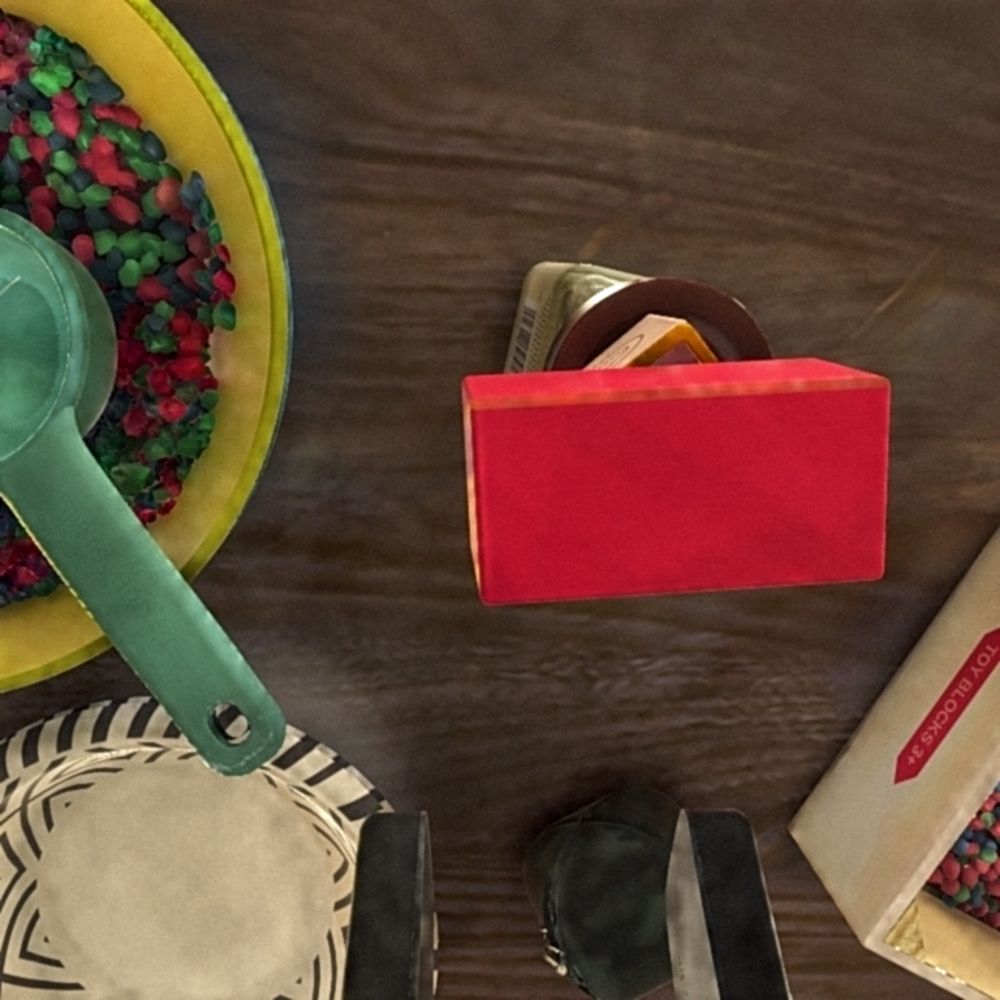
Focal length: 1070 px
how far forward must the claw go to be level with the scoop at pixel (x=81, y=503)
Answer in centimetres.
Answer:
11.0 cm
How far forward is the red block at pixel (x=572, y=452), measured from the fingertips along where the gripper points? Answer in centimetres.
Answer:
5.1 cm
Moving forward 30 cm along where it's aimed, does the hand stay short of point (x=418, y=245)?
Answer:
no
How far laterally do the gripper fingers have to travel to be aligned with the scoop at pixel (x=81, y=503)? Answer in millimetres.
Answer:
left 97 mm
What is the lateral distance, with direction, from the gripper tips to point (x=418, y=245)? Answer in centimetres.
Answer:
left 2.9 cm
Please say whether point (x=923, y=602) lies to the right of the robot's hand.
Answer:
yes
